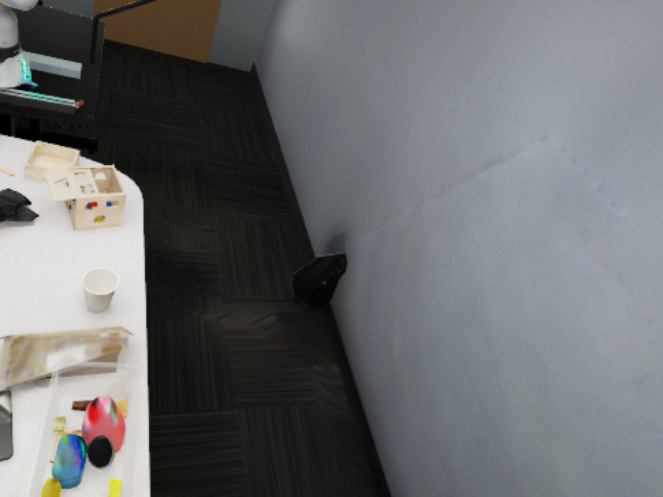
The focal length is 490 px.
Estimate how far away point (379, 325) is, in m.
2.197
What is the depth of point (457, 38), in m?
1.899
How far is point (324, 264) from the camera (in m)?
2.578
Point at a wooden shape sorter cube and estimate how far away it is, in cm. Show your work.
Pixel: (59, 191)
Opposite edges: (83, 166), (90, 229)
Span in pixels = √((90 - 83)² + (229 - 166)²) = 63 px
Physical span ≈ 19.4 cm
Distance = focal length × physical span / span in pixels = 490 × 19.4 / 63 = 150.9 cm
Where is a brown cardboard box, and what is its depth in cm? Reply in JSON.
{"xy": [78, 346], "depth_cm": 119.1}
